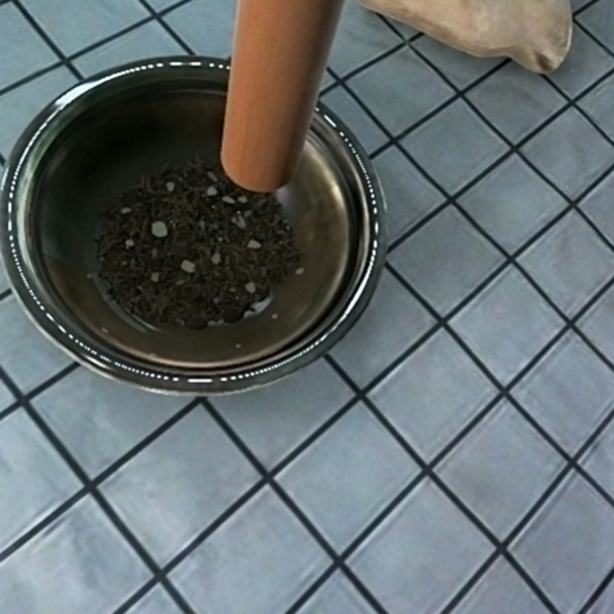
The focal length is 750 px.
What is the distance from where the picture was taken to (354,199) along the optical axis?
28.3 centimetres

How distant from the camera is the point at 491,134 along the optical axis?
351 mm

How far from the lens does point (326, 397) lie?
0.952ft

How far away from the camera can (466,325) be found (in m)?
0.31

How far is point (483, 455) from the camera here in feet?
0.96

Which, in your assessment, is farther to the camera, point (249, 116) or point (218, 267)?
point (218, 267)

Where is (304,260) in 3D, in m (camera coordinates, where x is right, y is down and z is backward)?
(-0.001, -0.019, -0.300)

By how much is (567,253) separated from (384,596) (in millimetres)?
169

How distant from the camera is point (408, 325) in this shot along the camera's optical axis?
0.31 metres

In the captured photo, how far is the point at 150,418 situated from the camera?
0.28 metres

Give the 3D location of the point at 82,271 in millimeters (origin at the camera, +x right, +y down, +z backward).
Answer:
(-82, -13, -280)

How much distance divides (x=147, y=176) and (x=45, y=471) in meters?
0.12

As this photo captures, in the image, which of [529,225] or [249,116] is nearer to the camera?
[249,116]

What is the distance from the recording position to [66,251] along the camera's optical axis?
0.27 m

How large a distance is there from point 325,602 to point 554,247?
0.591 feet

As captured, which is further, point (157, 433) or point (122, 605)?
point (157, 433)

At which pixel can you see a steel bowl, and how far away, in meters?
[49,172], 0.268 meters

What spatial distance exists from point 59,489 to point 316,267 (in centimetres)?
11.9
